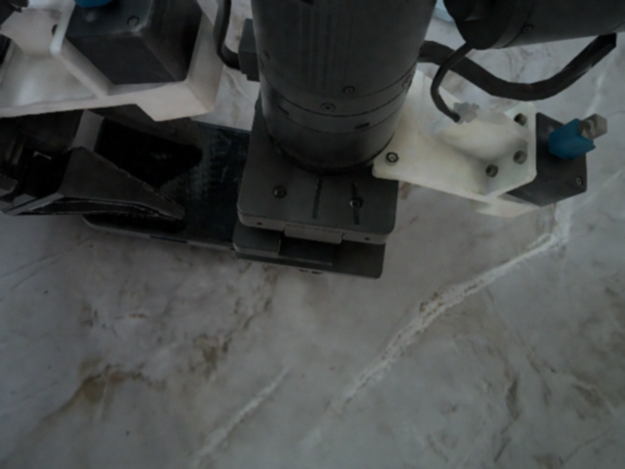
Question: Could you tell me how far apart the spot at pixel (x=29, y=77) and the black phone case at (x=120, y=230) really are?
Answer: I get 109 millimetres.

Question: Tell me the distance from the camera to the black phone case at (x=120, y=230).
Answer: About 294 millimetres.

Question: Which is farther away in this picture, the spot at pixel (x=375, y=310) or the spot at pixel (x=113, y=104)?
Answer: The farther one is the spot at pixel (x=375, y=310).

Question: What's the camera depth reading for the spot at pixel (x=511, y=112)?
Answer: Its depth is about 243 millimetres.

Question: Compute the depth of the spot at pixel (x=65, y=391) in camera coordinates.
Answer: It's roughly 275 millimetres from the lens.

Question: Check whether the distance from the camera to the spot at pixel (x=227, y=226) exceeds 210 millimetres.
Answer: yes

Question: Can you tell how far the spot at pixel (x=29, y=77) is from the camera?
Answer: 200 millimetres or so.

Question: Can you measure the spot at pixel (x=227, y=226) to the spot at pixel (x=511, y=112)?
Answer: I'd say 157 millimetres.

